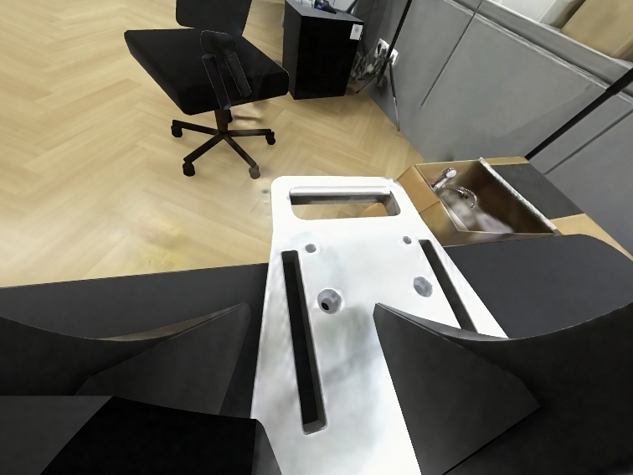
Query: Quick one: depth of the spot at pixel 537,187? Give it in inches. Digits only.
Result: 28.8
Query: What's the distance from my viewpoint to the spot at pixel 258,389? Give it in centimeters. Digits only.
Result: 10.8
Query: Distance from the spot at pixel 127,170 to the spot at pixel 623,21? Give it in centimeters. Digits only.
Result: 212.3
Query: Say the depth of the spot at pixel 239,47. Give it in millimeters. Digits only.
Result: 974
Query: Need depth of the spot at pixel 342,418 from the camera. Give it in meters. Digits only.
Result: 0.109
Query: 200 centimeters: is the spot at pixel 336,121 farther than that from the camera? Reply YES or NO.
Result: NO
